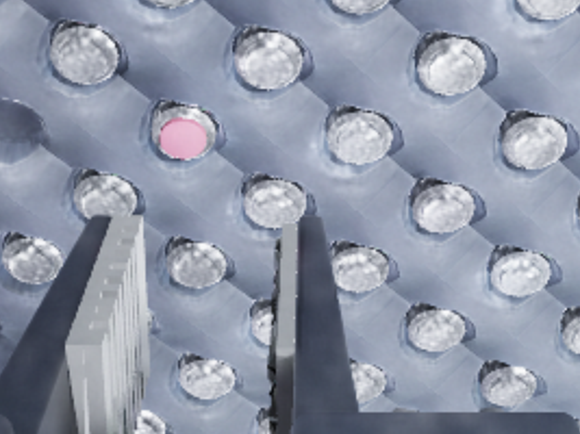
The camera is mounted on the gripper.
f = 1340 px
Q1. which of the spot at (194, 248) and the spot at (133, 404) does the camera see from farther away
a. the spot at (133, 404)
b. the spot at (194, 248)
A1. b. the spot at (194, 248)

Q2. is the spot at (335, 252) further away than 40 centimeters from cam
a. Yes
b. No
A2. b. No

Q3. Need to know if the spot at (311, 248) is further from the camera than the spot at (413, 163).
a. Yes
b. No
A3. b. No

